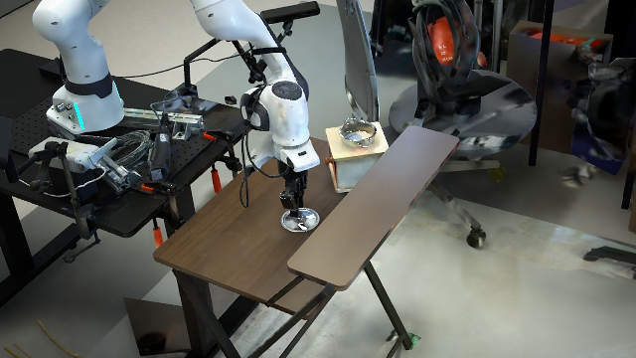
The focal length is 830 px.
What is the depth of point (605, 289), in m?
2.836
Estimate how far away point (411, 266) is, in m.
2.993
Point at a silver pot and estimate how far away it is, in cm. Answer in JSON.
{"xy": [356, 140], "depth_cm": 212.5}
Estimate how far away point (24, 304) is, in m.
2.949
